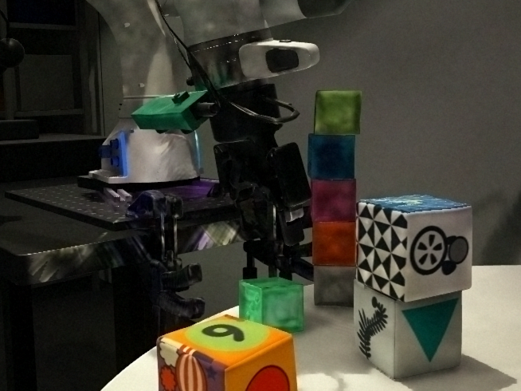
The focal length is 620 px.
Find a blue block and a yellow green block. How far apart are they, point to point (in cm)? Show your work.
Blue block: pixel (327, 153), depth ≈ 74.6 cm
Yellow green block: pixel (327, 113), depth ≈ 74.2 cm
Difference in the image plane ≈ 4.8 cm
Depth difference = 74.6 - 74.2 = 0.4 cm
Distance = √(difference in the image plane² + depth difference²) = √(4.8² + 0.4²) = 4.8 cm
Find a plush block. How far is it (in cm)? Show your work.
Location: (409, 257)
Edge pixels: (356, 248), (472, 248)
Size in pixels = 472 - 356 = 116 px
True size ≈ 10.4 cm
Depth = focal length · true size / size in pixels = 620 · 10.4 / 116 = 55.6 cm
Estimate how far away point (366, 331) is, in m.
0.595
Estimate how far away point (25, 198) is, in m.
1.113
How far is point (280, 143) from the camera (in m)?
2.196
